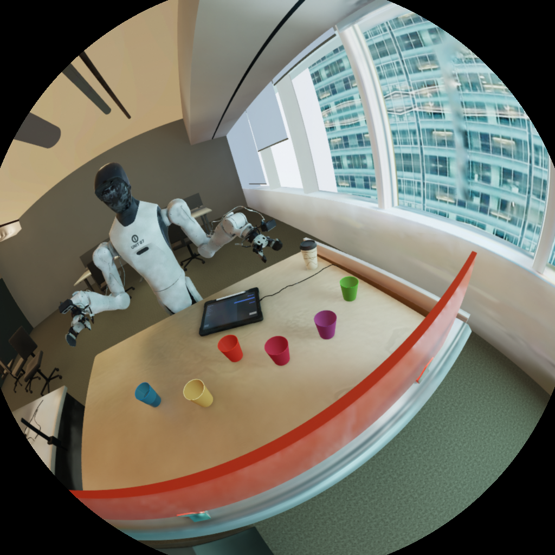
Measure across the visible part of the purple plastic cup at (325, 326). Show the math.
True size ≈ 10.5 cm
Edges: (325, 310), (325, 339)
Size in pixels = 339 - 310 = 29 px
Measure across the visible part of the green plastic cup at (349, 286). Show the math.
True size ≈ 10.6 cm
Edges: (349, 276), (349, 301)
Size in pixels = 301 - 276 = 25 px
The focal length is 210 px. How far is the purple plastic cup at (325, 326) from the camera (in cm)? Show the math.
Depth = focal length * true size / size in pixels = 210 * 10.5 / 29 = 76.0 cm
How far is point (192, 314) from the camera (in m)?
1.031
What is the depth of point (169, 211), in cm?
87.9
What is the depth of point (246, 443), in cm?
44.6
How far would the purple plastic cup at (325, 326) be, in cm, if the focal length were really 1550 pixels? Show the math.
Depth = focal length * true size / size in pixels = 1550 * 10.5 / 29 = 561.2 cm
